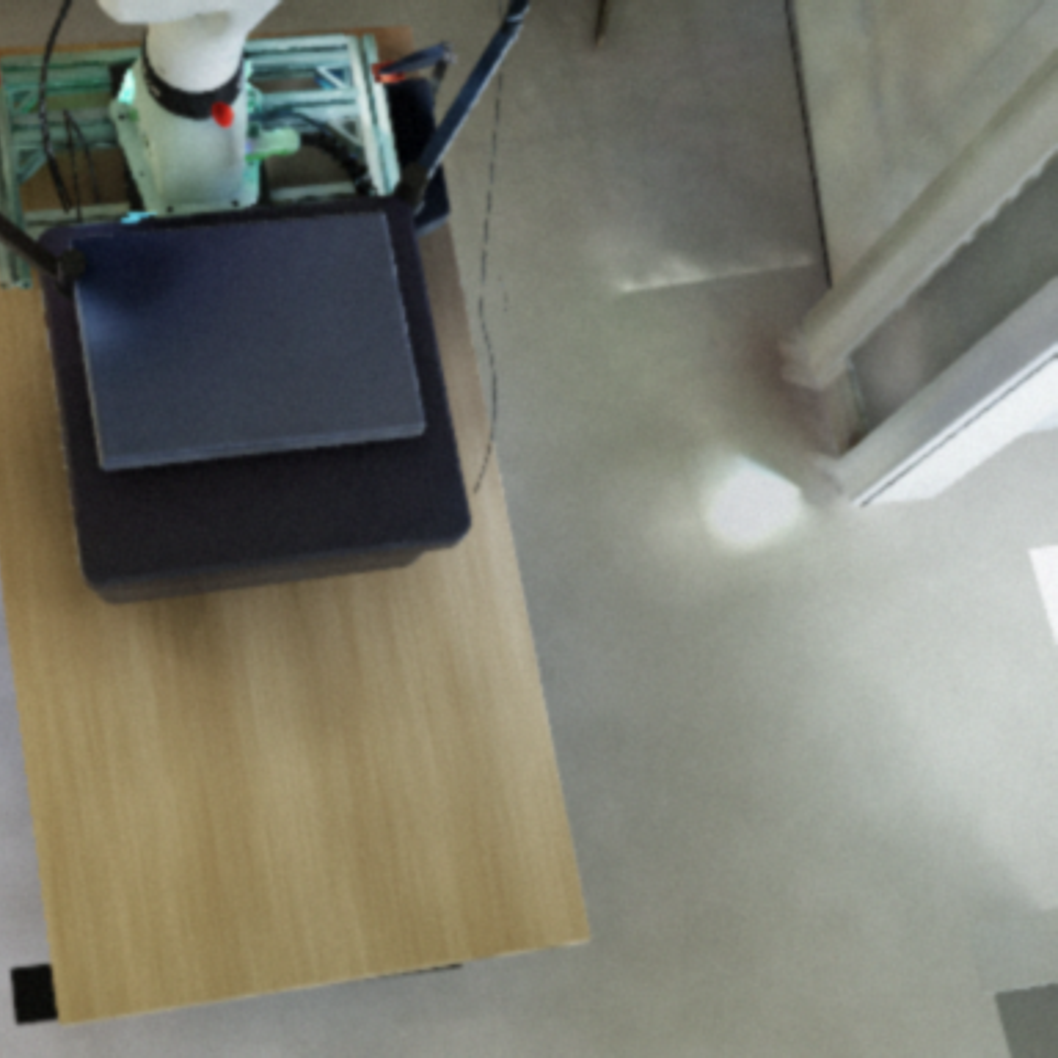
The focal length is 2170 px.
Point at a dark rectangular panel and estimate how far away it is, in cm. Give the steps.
Location: (232, 348)
Opposite edges: (82, 354), (404, 319)
Size in pixels = √((404 - 82)² + (354 - 319)²) = 324 px
Actual size ≈ 36.0 cm
Distance from the camera = focal length · actual size / size in pixels = 2170 · 36.0 / 324 = 241.1 cm
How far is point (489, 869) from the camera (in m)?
2.47
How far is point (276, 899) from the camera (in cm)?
242.6
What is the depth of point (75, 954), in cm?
237.7
